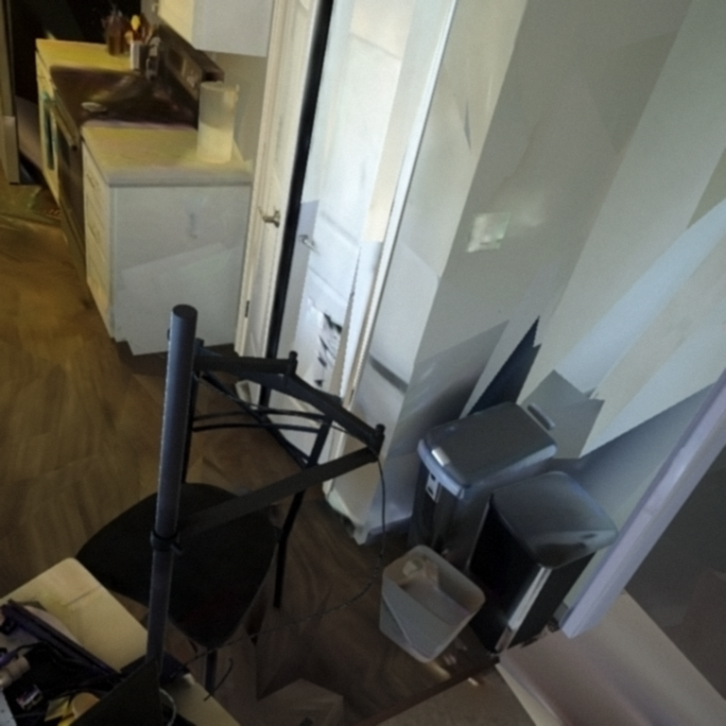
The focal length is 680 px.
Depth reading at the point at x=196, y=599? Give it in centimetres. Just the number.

171

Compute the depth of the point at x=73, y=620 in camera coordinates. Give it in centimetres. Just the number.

133

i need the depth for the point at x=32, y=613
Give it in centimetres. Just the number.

129

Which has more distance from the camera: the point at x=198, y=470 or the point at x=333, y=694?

point at x=198, y=470

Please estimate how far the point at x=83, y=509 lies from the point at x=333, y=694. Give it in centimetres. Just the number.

109

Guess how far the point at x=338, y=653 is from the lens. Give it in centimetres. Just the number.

219

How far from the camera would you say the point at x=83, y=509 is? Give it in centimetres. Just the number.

244

